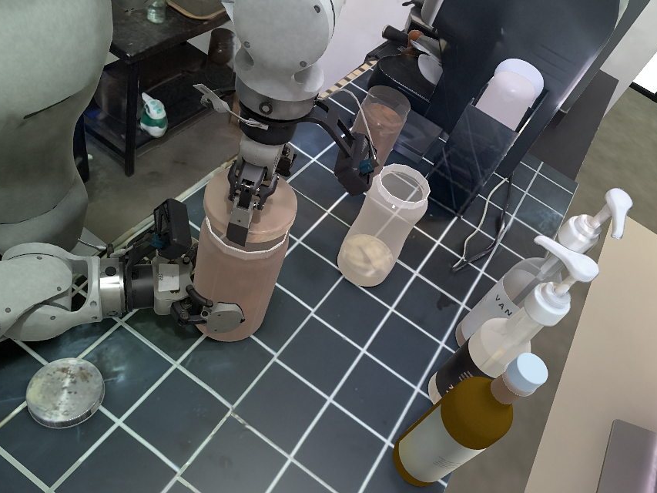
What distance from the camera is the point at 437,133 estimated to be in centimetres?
115.6

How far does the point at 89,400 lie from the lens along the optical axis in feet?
2.097

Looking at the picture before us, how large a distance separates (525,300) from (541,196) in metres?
0.650

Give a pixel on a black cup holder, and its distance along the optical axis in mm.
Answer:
[480, 149], 932 mm

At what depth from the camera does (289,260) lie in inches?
34.25

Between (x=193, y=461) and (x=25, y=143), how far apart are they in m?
0.479

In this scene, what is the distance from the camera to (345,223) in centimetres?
95.7

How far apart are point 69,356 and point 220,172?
1.044 ft

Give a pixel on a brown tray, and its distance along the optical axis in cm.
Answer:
[185,15], 182.5 cm

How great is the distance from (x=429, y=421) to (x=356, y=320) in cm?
24.8

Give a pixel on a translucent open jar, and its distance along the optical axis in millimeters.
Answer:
[369, 243], 796 millimeters

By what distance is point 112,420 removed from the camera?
648 mm

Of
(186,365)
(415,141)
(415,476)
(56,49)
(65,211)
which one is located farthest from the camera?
(415,141)

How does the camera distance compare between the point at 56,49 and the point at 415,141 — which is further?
the point at 415,141

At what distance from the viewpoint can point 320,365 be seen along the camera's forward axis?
76.6 cm

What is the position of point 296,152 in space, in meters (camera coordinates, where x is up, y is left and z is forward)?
(0.189, 0.063, 1.042)

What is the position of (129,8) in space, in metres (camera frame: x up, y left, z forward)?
(0.359, 0.299, 0.793)

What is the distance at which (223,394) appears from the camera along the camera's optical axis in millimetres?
704

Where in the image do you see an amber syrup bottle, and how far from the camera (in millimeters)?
[471, 406], 546 millimeters

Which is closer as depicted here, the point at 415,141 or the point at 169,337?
the point at 169,337

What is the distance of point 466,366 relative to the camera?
68.5 cm
